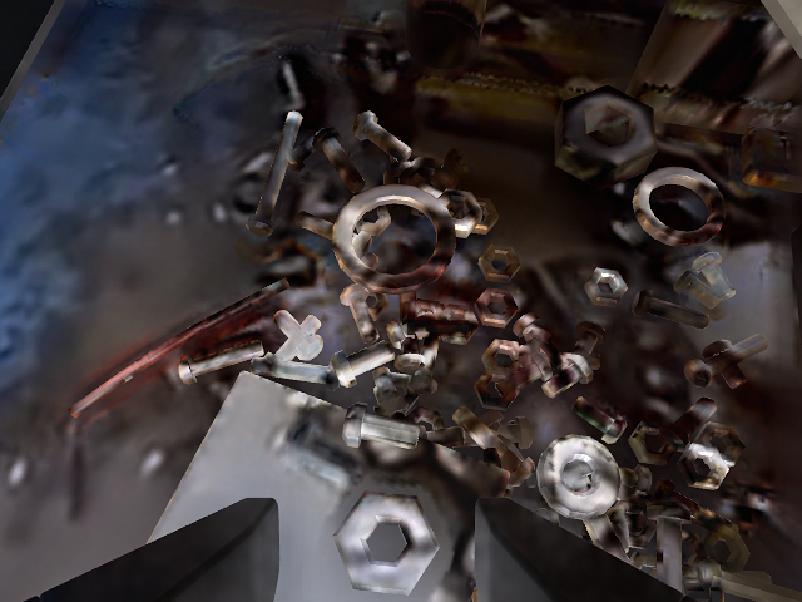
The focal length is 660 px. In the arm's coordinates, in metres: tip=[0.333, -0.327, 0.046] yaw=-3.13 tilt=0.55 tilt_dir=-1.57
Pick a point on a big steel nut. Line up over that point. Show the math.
Big steel nut: at (588, 107)
Spot straight below the gripper: (379, 544)
Offset right in the picture ≈ 0.041 m
Offset up in the picture ≈ 0.083 m
Picture right, in the arm's axes = (cos(yaw), sin(yaw)) = (cos(-3.13), sin(-3.13)) = (-1.000, -0.012)
Picture up, in the arm's axes = (-sin(yaw), cos(yaw)) = (0.012, -1.000)
Move = offset right * picture right + offset up * picture up = 0.041 * (-1.000, -0.012) + 0.083 * (0.012, -1.000) = (-0.040, -0.083) m
Target = tip + move = (0.333, -0.327) + (-0.040, -0.083) = (0.293, -0.410) m
Distance to move = sqrt((-0.040)^2 + (-0.083)^2) = 0.092 m
Already lined up (within 0.02 m)? 0.092 >= 0.02, so no
